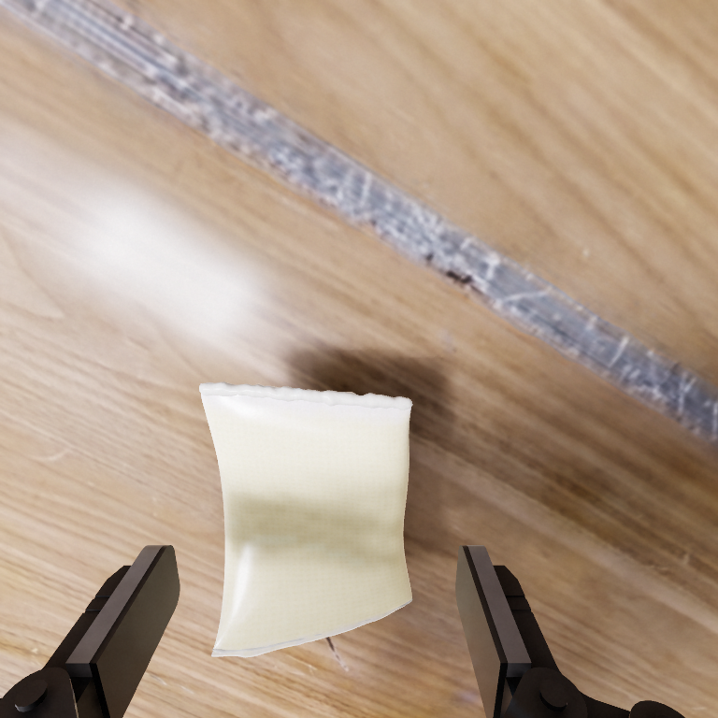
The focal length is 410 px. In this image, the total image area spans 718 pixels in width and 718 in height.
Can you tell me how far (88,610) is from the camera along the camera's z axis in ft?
0.34

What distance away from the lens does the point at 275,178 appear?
15.6cm

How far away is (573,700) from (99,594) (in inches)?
4.47

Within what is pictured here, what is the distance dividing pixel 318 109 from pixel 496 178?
2.78 inches

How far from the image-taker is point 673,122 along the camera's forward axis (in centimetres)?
15.1

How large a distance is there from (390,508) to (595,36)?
0.18 meters

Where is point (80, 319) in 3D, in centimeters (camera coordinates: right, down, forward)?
(-11.5, -1.6, 17.1)

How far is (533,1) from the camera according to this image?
0.14m

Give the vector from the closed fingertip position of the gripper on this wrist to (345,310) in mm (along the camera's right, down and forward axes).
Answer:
(7, -82, 38)

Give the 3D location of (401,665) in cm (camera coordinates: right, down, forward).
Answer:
(2.3, 16.6, 22.5)

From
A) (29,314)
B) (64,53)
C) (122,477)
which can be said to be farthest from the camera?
(122,477)

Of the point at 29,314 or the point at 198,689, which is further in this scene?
the point at 198,689

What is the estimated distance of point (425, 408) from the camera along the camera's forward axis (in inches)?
7.20

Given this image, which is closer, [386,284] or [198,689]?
[386,284]

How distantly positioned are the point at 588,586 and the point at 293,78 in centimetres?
26.5

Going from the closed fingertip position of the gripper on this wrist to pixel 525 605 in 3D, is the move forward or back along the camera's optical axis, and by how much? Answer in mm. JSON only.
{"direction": "back", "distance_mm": 26}

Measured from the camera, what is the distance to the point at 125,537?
20.1 centimetres

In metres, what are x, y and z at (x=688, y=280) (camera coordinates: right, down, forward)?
(0.133, -0.032, 0.167)

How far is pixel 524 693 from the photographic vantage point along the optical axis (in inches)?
3.19

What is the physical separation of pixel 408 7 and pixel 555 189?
3.23 inches

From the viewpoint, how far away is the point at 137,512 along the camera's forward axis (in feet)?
0.65

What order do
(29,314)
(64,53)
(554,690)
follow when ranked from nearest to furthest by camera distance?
(554,690)
(64,53)
(29,314)

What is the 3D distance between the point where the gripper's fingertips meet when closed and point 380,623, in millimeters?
117

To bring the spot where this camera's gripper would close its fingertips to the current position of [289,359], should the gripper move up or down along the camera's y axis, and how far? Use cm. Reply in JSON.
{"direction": "up", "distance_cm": 6.2}

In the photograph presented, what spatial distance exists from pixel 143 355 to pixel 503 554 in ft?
0.63

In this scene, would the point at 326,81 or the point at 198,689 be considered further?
the point at 198,689

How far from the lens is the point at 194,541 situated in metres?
0.20
